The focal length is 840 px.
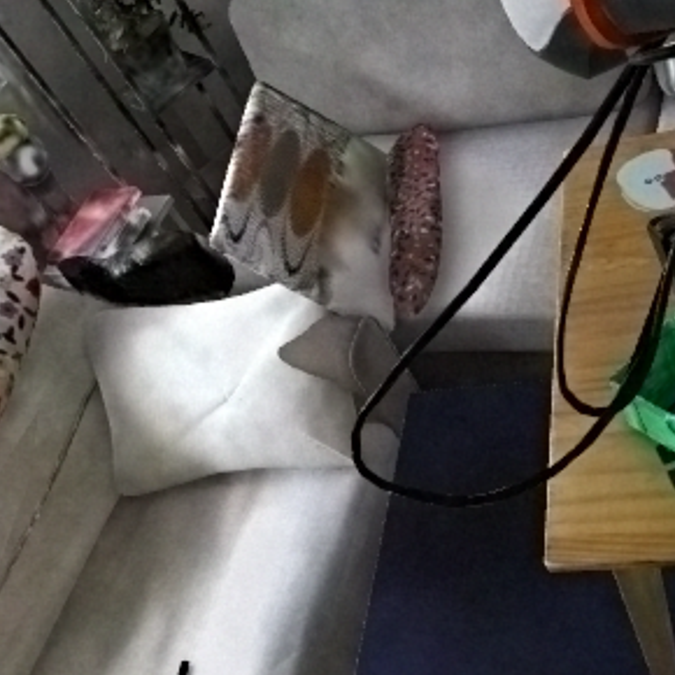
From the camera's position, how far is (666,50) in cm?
26.2

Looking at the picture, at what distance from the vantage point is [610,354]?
712 mm

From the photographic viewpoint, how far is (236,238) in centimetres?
146.0

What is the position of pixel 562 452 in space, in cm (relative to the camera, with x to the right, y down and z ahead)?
(18.6, 9.5, 66.9)

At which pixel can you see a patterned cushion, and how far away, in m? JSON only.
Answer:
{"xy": [275, 199], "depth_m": 1.585}

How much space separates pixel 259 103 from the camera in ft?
5.800

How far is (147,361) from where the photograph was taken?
167.6cm

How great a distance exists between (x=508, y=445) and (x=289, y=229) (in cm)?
55.8

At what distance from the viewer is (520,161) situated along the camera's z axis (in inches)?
70.04

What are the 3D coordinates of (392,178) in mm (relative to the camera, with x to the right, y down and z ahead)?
(126, -337, 1833)

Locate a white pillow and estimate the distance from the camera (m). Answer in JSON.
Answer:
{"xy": [201, 357], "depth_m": 1.635}

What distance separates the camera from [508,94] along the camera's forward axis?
5.967 feet

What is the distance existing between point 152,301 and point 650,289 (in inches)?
50.74

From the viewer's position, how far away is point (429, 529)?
4.254 feet
